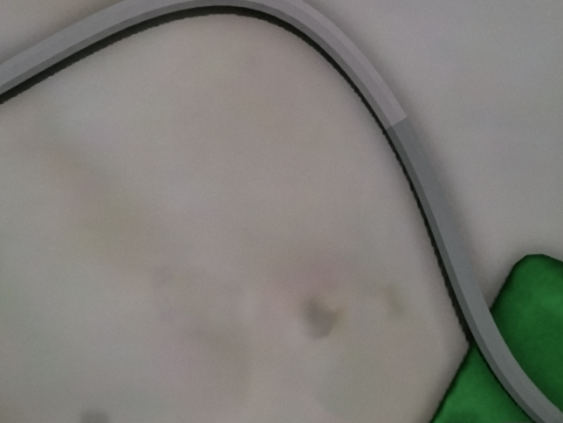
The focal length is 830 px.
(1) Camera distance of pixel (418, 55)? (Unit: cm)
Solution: 21.1 cm
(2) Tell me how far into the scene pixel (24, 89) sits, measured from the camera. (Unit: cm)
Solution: 20.7 cm
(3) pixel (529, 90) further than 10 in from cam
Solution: No
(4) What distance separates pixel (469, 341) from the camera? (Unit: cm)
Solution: 21.9 cm
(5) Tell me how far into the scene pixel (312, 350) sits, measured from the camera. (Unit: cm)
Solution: 21.7 cm
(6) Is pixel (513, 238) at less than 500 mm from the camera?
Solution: Yes
